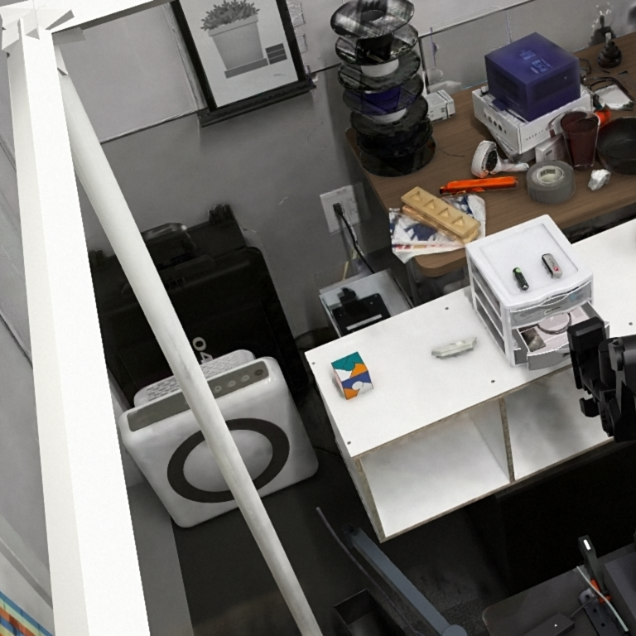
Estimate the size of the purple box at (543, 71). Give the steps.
Physical size ≈ 23.1 cm
Endpoints: (491, 95), (576, 56)
Size in pixels = √((576 − 491)² + (95 − 56)²) = 94 px
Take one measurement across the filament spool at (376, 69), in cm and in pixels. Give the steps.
Physical size ≈ 20.2 cm
Endpoints: (338, 76), (420, 62)
Size in pixels = √((420 − 338)² + (76 − 62)²) = 83 px
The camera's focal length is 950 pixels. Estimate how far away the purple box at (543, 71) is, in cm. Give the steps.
Distance from the camera = focal length × physical size / size in pixels = 950 × 23.1 / 94 = 233.5 cm
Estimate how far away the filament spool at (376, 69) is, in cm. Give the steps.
Distance from the camera = focal length × physical size / size in pixels = 950 × 20.2 / 83 = 231.2 cm
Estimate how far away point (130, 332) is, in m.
2.555
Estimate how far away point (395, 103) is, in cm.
229.4
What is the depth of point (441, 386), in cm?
183.6
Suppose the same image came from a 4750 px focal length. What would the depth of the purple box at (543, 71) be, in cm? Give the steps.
Distance from the camera = focal length × physical size / size in pixels = 4750 × 23.1 / 94 = 1167.3 cm
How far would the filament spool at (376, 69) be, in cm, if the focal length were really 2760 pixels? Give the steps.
Distance from the camera = focal length × physical size / size in pixels = 2760 × 20.2 / 83 = 671.7 cm
